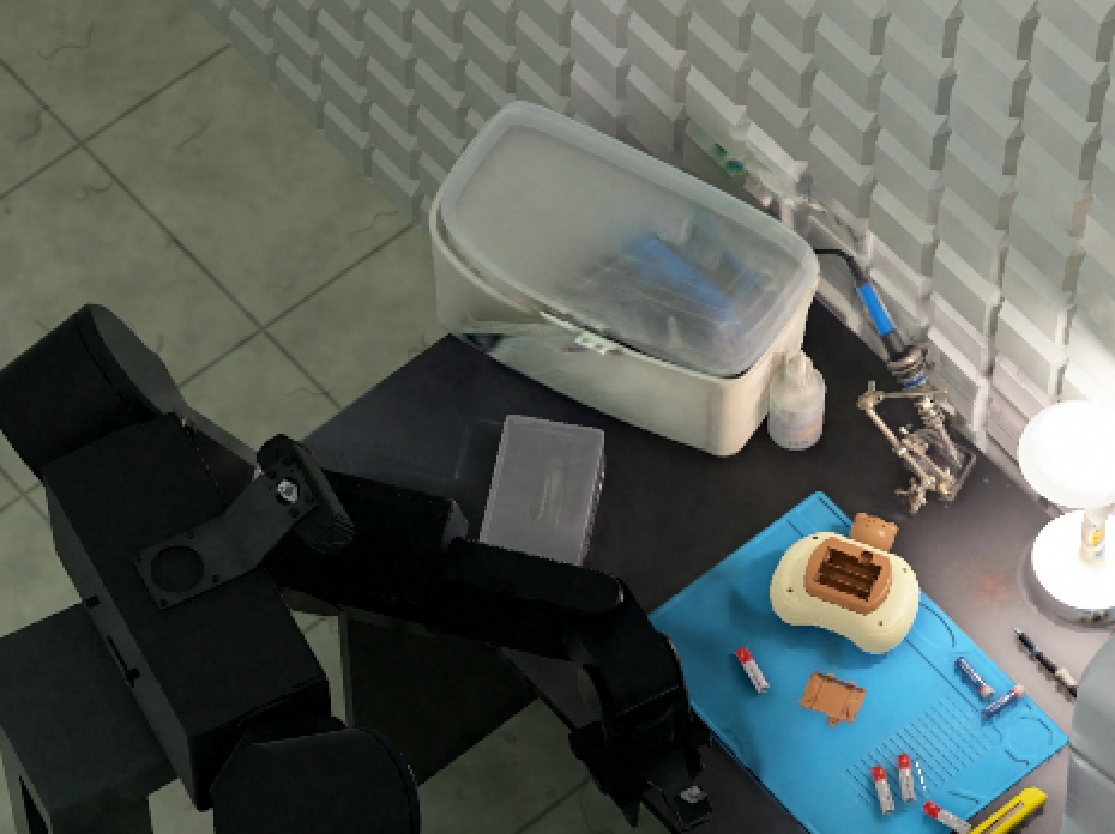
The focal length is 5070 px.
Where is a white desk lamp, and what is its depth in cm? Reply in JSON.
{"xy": [1094, 456], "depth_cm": 421.9}
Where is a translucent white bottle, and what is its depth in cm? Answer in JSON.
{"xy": [790, 422], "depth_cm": 444.4}
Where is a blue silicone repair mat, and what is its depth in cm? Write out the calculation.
Position in the image: (950, 753)
Opposite edges: (724, 561), (970, 818)
Size in the image = √((970 - 724)² + (818 - 561)²) = 356 px
Actual size ≈ 32.1 cm
Depth = focal length × actual size / size in the image = 5070 × 32.1 / 356 = 457.2 cm
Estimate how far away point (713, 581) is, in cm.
440.7
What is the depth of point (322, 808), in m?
3.606
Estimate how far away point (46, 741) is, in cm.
377.4
